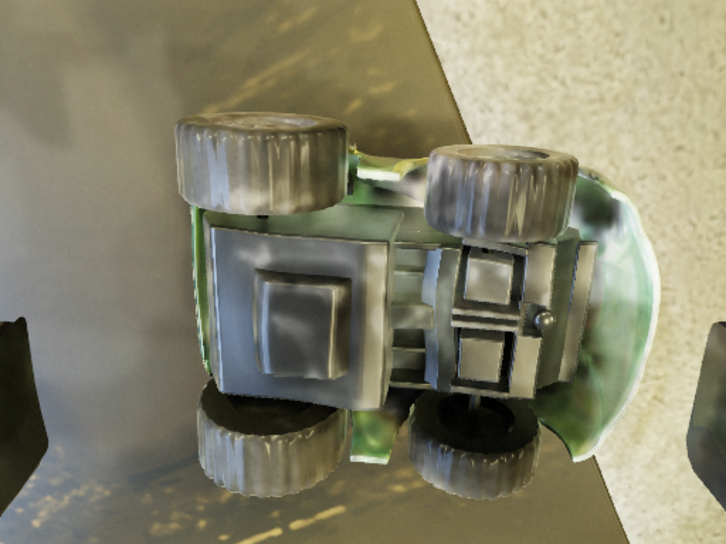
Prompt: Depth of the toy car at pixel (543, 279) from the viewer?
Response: around 4.2 inches

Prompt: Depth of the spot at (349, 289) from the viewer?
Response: around 4.1 inches

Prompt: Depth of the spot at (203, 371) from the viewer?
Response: around 6.4 inches

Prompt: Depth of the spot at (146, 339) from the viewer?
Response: around 6.3 inches

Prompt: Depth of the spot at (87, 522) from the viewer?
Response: around 7.1 inches

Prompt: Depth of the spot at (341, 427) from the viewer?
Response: around 4.7 inches

